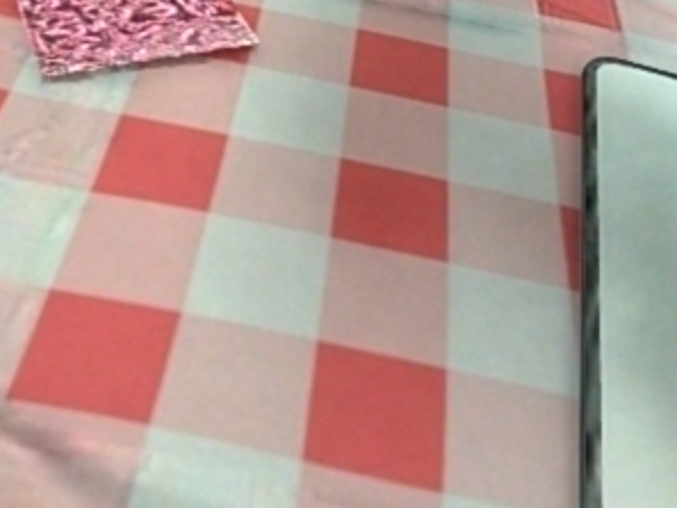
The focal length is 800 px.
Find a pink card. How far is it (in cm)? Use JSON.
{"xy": [201, 3], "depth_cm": 34.1}
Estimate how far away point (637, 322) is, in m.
0.259
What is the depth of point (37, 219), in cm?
25.9
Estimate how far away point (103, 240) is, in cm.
25.7
